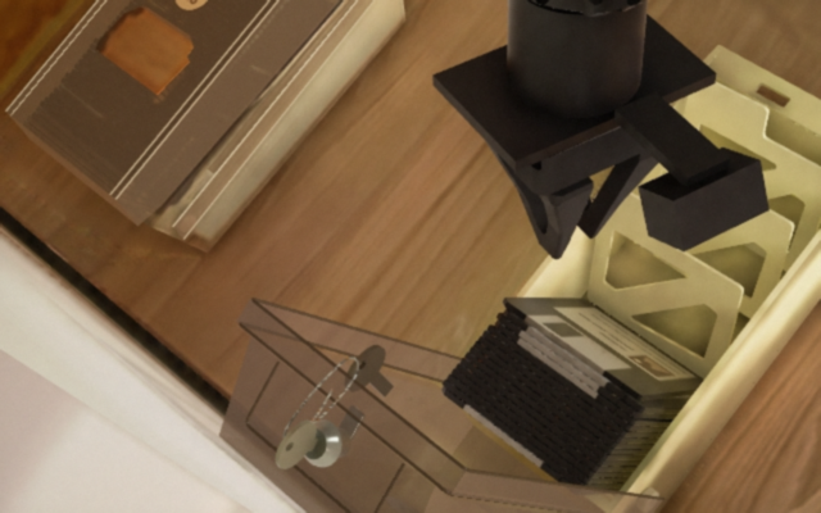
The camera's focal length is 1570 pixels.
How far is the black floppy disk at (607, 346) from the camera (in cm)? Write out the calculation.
Actual span ≈ 9.4 cm
Endpoints: (534, 297), (680, 396)
Span in pixels = √((680 - 534)² + (396 - 297)²) = 176 px
Distance = focal length · actual span / span in pixels = 1570 · 9.4 / 176 = 83.9 cm
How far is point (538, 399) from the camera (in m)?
0.777
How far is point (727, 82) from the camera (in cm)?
84.9
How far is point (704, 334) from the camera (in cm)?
86.0
